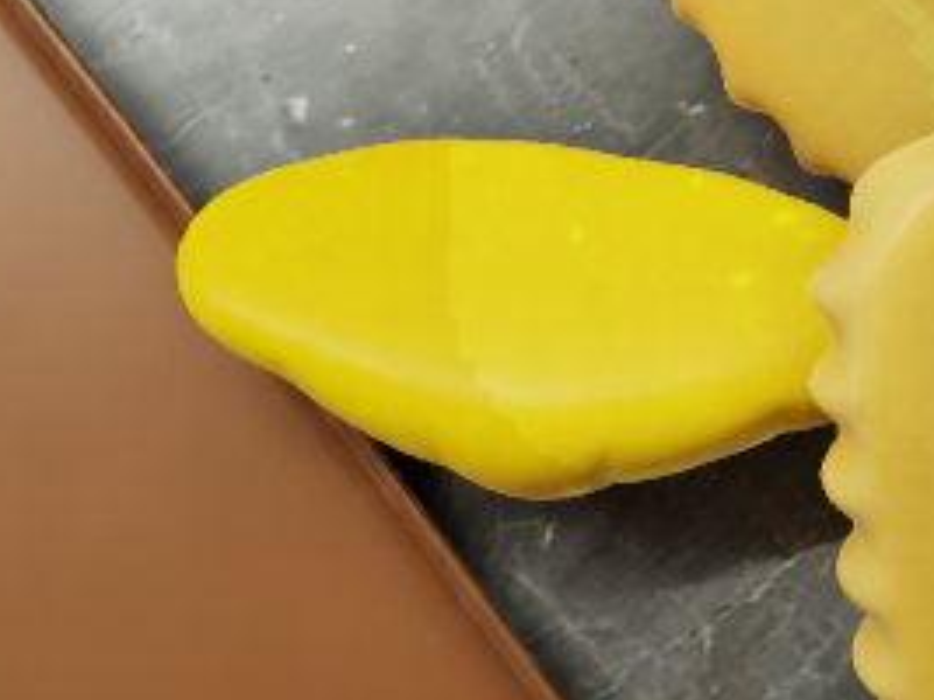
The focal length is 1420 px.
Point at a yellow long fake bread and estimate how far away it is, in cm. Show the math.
Location: (613, 302)
Edge pixels: (491, 489), (522, 144)
Size in the image = sqrt((522 - 491)^2 + (489 - 144)^2) = 346 px
True size: about 6.0 cm
Depth = focal length * true size / size in the image = 1420 * 6.0 / 346 = 24.6 cm
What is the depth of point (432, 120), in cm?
27.7
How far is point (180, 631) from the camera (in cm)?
27.2
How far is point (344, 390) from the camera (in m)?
0.232
